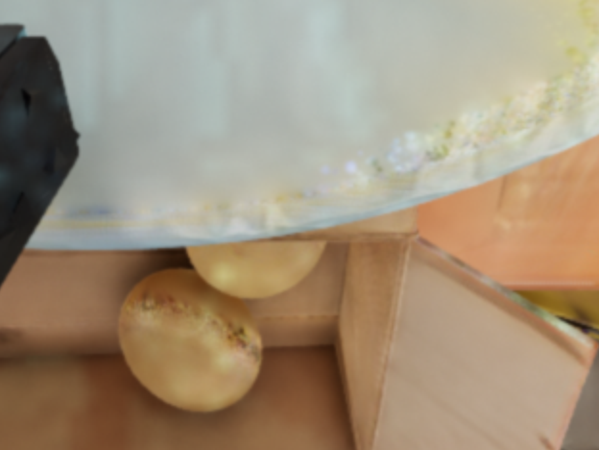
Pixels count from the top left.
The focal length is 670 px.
Operator: Is the point at x=79, y=183 set back farther from the camera than the point at x=135, y=277?
Robot: No.
Operator: distance the rounded yellowish produce seen at x=189, y=339 and the point at x=166, y=274
Round it.
Robot: Around 1 inch.
Operator: How far away does the rounded yellowish produce seen at x=189, y=339 sit from the point where this was shot? Round it.
Robot: Around 10 inches.
